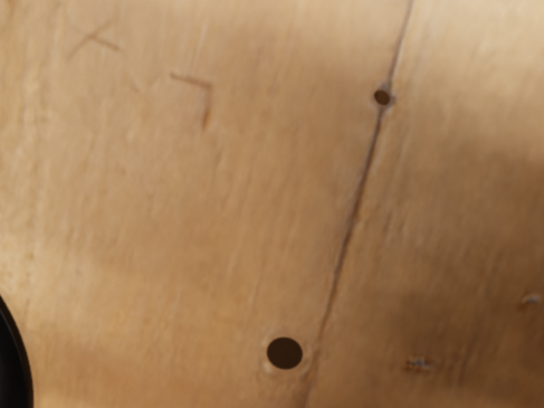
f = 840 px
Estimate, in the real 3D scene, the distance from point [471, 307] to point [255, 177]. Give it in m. Looks like 0.059 m.
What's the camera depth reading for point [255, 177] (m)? 0.198 m or so.
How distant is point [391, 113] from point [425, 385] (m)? The distance is about 0.067 m.
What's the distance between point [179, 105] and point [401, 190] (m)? 0.055 m or so.
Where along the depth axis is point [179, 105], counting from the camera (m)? It's 0.197 m away.
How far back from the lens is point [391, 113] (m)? That's 0.186 m.
